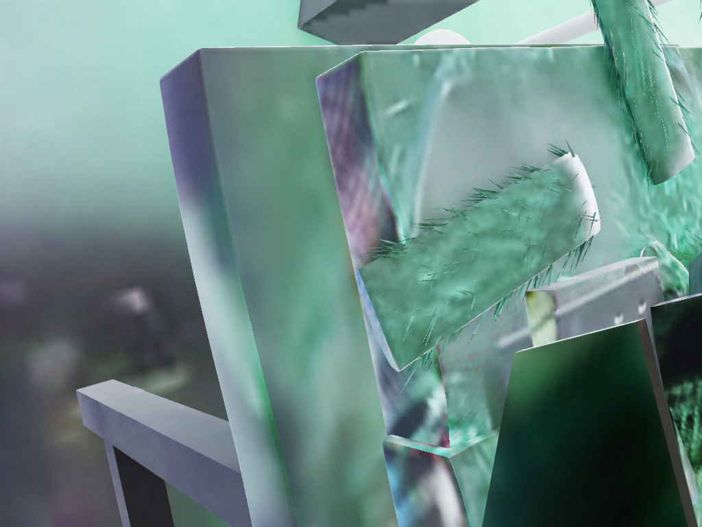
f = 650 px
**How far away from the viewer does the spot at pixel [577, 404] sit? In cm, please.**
19

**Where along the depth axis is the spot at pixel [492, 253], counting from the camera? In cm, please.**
28

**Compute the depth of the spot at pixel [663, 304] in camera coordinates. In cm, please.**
32

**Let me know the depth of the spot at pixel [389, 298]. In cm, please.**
25

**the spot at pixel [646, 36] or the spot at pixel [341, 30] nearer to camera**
spot at pixel [646, 36]

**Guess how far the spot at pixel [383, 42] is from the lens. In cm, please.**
102

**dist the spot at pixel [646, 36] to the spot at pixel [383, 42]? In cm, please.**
71

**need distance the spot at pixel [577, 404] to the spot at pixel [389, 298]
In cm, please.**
8

